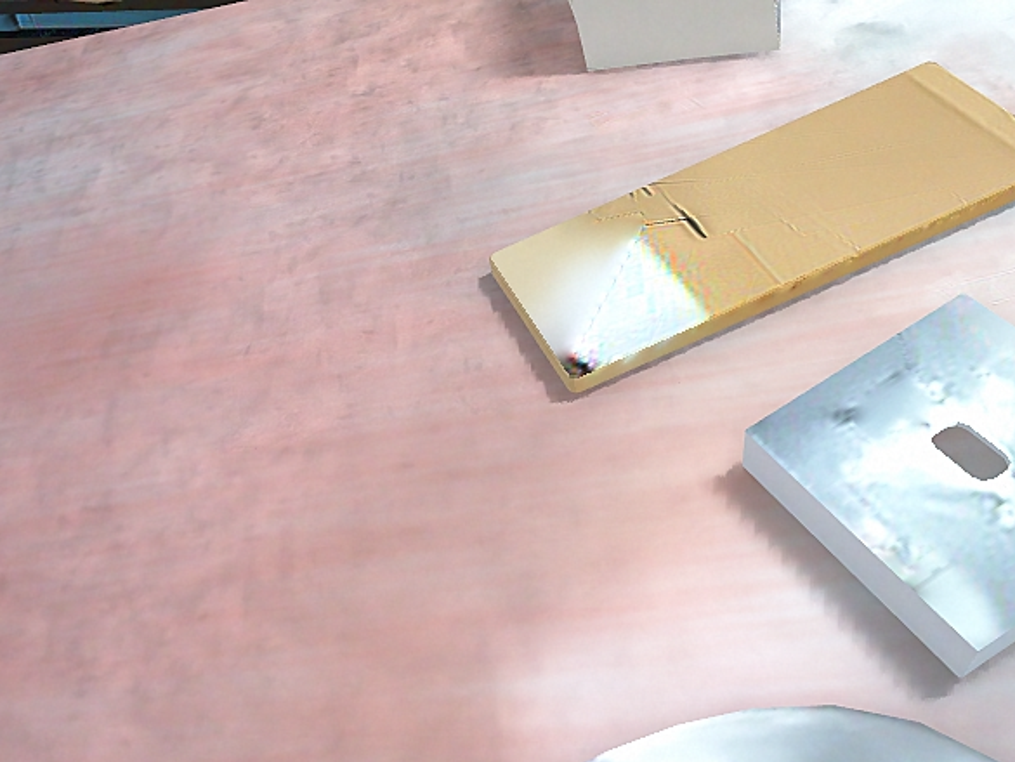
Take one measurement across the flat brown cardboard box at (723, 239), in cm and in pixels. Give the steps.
Physical size ≈ 30.1 cm
Edge pixels: (527, 326), (1011, 113)
Apparent size = √((1011 − 527)² + (326 − 113)²) = 529 px
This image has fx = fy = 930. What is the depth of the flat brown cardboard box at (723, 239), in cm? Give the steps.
Depth = focal length × physical size / apparent size = 930 × 30.1 / 529 = 52.9 cm
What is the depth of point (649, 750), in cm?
37.3
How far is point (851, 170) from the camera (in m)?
0.533
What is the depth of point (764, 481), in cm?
44.9
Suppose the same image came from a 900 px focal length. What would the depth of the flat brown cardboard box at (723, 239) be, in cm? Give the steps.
Depth = focal length × physical size / apparent size = 900 × 30.1 / 529 = 51.2 cm
